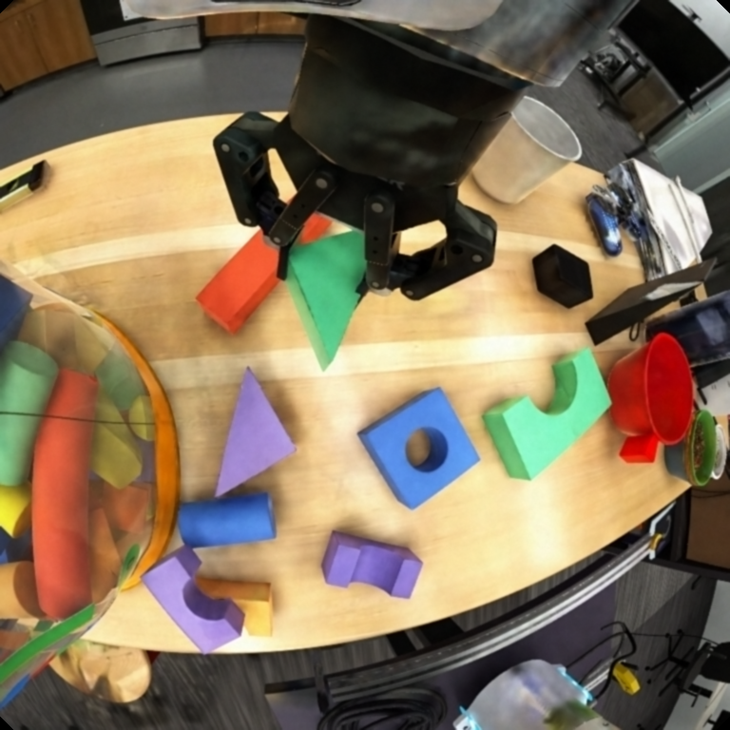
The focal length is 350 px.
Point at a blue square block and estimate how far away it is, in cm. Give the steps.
Pixel: (444, 451)
Opposite edges: (381, 473), (460, 423)
Span in pixels = sqrt((460 - 381)^2 + (473 - 423)^2) = 93 px
True span ≈ 7.9 cm
Depth = focal length * true span / span in pixels = 350 * 7.9 / 93 = 29.7 cm
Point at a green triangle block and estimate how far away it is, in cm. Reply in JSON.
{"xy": [315, 295], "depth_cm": 19.6}
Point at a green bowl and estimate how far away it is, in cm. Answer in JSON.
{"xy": [711, 452], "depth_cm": 36.4}
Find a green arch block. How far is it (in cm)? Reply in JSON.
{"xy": [535, 444], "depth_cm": 30.1}
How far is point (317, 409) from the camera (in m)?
0.300
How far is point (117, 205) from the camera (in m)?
0.286
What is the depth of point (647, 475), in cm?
38.1
